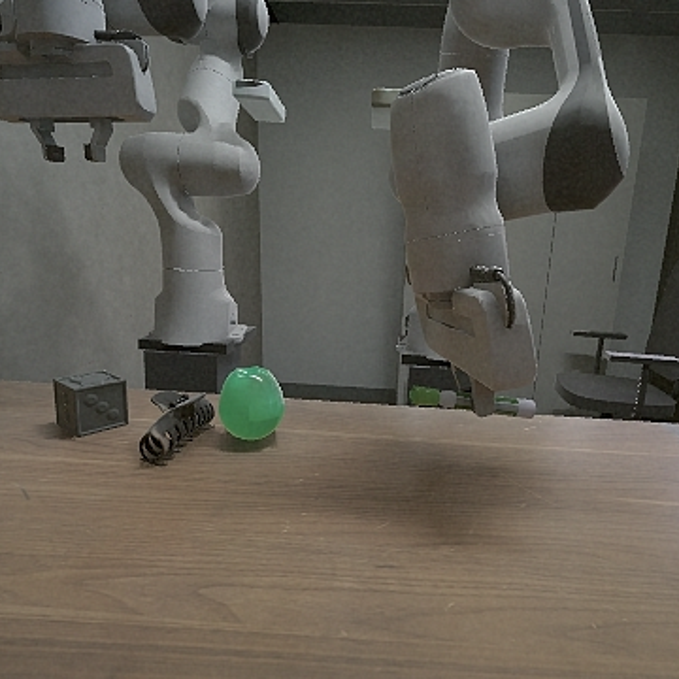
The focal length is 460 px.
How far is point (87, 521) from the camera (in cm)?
34.5
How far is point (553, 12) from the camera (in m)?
0.43
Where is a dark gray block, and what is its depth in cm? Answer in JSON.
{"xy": [104, 395], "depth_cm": 50.0}
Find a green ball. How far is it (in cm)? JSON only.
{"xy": [242, 400], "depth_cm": 46.8}
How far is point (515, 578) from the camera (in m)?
0.31
